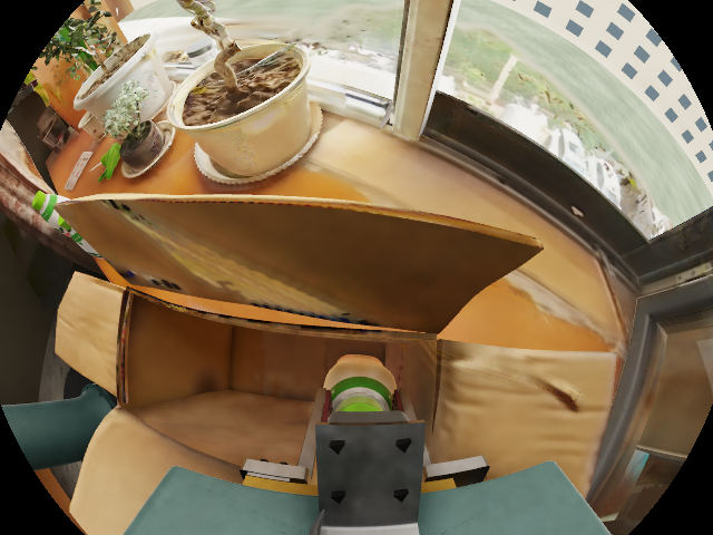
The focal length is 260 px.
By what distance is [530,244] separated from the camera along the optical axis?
2.08 inches

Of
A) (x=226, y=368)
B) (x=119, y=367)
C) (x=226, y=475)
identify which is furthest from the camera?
(x=226, y=368)

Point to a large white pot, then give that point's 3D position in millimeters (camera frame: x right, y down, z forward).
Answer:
(143, 64), at (-456, -435, 305)

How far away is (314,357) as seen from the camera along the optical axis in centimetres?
31.1

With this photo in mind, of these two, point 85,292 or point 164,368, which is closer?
point 85,292

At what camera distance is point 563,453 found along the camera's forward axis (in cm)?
7.2

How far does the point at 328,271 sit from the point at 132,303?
0.525 ft

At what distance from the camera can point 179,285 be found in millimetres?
124

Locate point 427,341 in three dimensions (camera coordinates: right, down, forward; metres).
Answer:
(0.040, 0.041, 0.140)

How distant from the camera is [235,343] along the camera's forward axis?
1.030 feet

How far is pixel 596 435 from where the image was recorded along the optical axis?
0.066 metres

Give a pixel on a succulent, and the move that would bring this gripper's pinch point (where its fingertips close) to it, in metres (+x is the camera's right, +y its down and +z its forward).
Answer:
[136, 152], offset (-0.437, -0.307, 0.209)

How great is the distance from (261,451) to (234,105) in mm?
383

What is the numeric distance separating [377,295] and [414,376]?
88 mm

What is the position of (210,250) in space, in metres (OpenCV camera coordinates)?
(-0.053, -0.006, 0.085)

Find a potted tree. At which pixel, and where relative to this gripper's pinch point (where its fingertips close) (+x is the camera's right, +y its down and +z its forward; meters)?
[244, 129], offset (-0.138, -0.246, 0.122)

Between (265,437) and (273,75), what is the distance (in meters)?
0.417

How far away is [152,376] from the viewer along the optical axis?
16.4 cm

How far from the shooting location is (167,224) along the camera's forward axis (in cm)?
7.3

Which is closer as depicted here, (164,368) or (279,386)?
(164,368)
